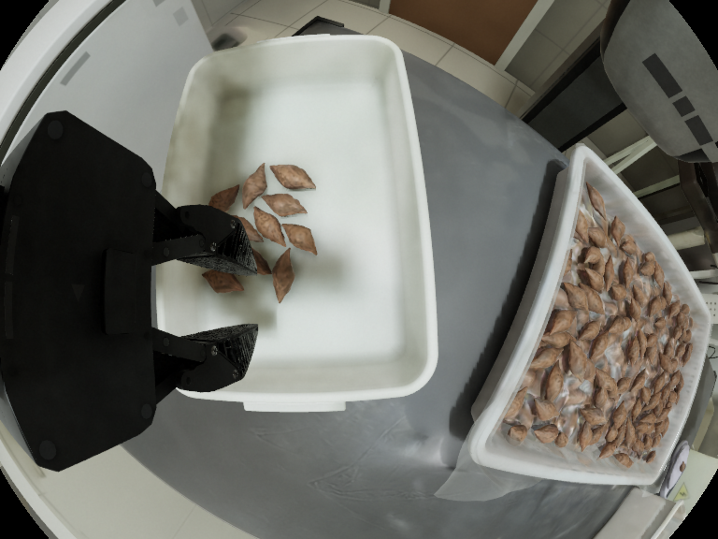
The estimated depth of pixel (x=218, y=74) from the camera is 26.8cm.
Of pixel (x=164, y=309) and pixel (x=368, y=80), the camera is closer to pixel (x=164, y=309).
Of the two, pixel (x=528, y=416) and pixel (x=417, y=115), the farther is pixel (x=417, y=115).
